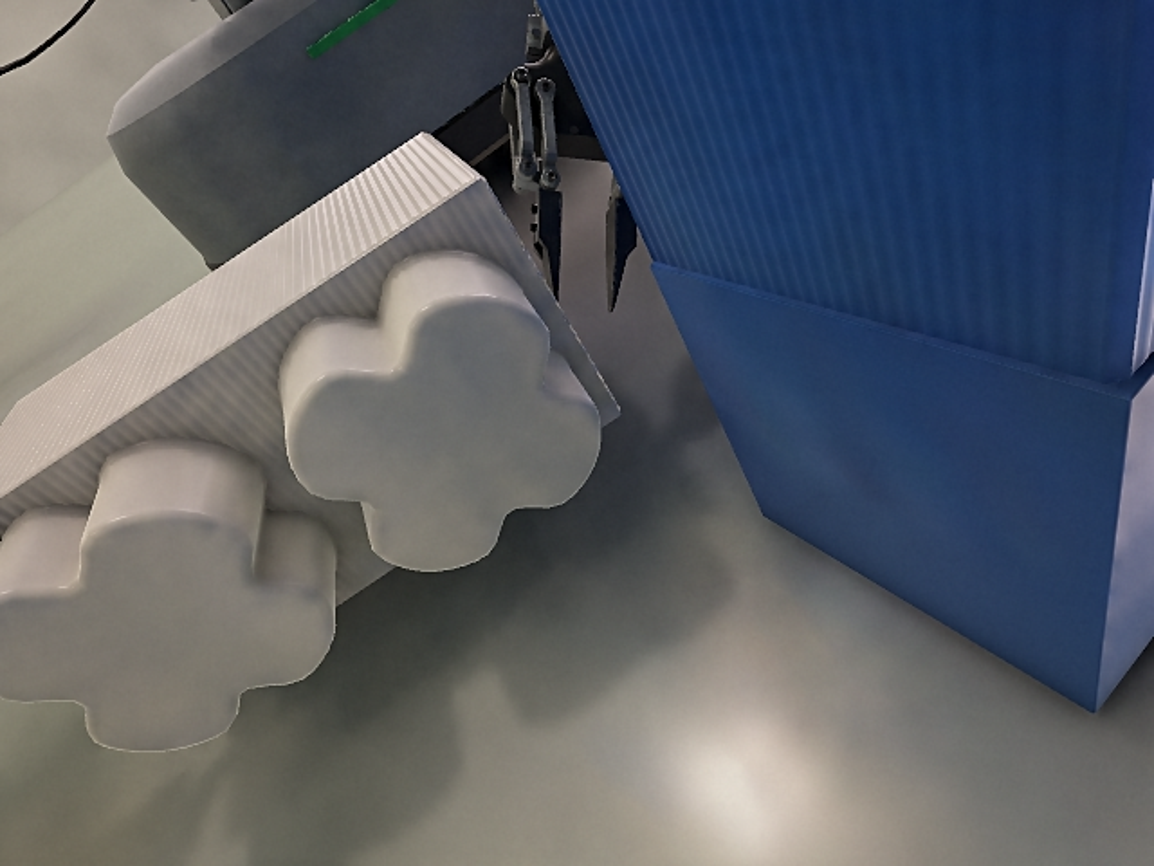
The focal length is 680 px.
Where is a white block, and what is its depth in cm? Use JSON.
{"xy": [127, 578], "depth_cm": 26.6}
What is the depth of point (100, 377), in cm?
35.5
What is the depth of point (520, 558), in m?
0.398
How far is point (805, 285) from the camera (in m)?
0.187
